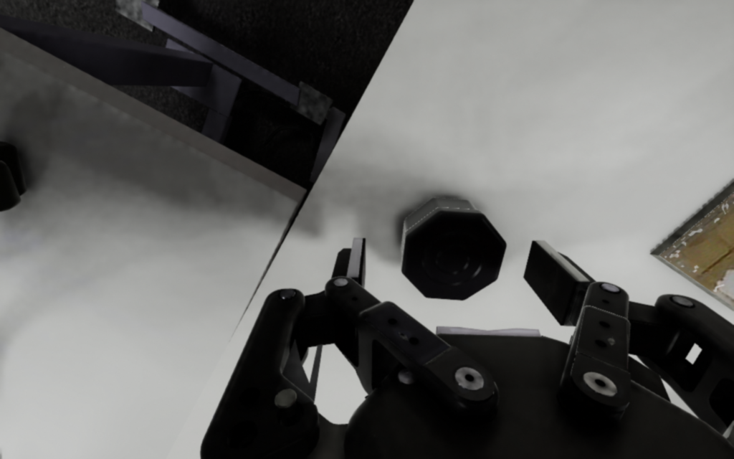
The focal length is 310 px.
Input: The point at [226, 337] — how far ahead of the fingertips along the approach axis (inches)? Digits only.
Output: 0.6
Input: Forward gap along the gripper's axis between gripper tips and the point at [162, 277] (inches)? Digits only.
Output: 0.6
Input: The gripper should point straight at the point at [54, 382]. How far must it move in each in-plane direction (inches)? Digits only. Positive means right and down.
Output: -11.5, 5.3
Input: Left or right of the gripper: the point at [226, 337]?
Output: left
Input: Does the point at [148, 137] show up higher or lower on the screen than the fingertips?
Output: higher
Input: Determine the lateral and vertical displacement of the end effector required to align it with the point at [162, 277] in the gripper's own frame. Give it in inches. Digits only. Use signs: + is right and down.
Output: -6.9, 1.3
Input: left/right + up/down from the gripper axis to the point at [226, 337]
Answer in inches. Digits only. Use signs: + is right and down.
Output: -5.6, 3.3
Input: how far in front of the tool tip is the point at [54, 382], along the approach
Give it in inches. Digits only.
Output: 0.6
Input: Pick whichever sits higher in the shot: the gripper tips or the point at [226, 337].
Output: the gripper tips
